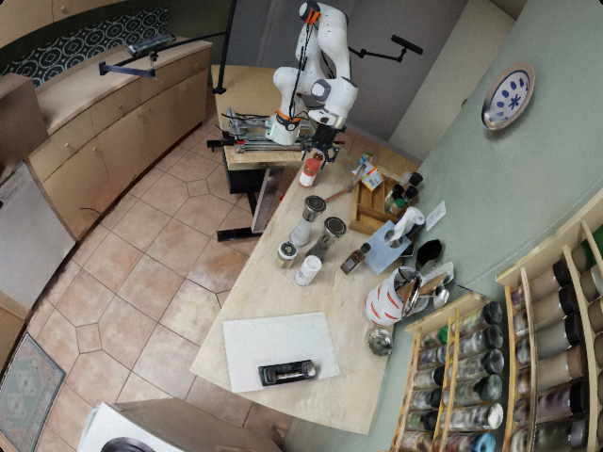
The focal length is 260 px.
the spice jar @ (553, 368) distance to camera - 17.8 cm
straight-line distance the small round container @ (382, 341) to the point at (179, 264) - 141.2 cm
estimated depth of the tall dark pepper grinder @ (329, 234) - 69.2 cm
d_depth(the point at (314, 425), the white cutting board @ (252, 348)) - 30.1 cm
